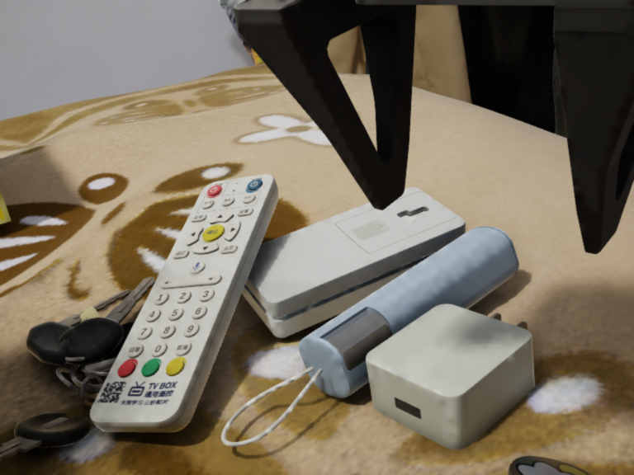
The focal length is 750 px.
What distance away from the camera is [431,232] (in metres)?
0.368

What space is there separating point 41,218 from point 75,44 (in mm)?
1083

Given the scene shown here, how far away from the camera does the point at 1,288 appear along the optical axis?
41.7 cm

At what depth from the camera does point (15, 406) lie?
322 millimetres

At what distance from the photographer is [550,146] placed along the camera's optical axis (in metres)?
0.485

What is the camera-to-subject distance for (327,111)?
217mm

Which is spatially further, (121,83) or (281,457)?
(121,83)

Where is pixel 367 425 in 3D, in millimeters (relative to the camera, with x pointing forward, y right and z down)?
(287, 19, 72)

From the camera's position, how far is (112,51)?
1509 mm

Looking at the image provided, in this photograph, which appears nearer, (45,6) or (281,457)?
(281,457)

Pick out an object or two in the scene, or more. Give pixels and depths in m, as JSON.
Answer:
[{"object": "white square charger adapter", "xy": [436, 373], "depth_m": 0.271}, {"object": "white tv remote", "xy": [180, 365], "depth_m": 0.299}, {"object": "light blue cylinder", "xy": [343, 375], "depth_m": 0.291}, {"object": "black-headed keys", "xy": [84, 347], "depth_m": 0.335}]

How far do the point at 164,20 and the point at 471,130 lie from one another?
1151mm

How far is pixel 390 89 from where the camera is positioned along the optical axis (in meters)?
0.241

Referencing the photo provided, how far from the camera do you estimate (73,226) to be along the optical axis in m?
0.476

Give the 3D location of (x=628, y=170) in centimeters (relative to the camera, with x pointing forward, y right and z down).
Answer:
(19.8, 8.2, -1.8)

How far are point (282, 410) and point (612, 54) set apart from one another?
7.88 inches

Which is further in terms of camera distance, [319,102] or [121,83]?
[121,83]

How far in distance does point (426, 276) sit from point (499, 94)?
4.243ft
